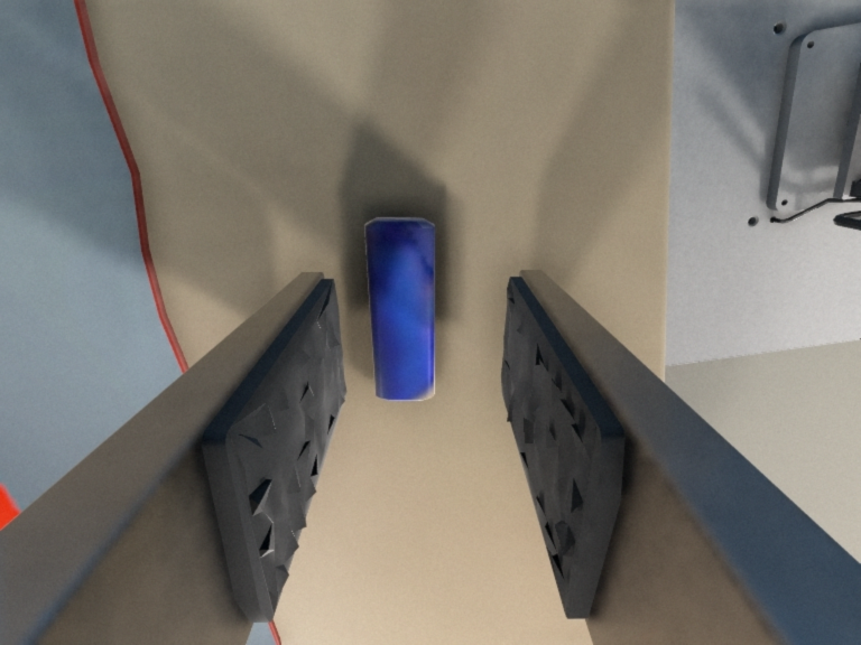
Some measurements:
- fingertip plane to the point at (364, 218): 0.01 m
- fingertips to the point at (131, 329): 0.06 m
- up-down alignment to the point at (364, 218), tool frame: up by 0.02 m
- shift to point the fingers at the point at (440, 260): right by 0.00 m / up by 0.01 m
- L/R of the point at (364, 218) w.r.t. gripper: left
